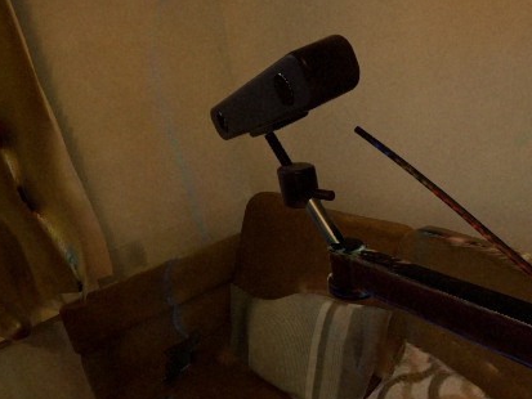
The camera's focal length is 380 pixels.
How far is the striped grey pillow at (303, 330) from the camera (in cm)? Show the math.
Actual span: about 29.1 cm
Endpoints: (289, 397), (312, 293)
Span in pixels = sqrt((312 - 289)^2 + (397 - 293)^2) = 107 px
Depth = focal length * actual span / span in pixels = 380 * 29.1 / 107 = 103.3 cm
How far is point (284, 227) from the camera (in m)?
1.352
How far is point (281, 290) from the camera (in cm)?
133.0
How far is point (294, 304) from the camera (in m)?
1.147
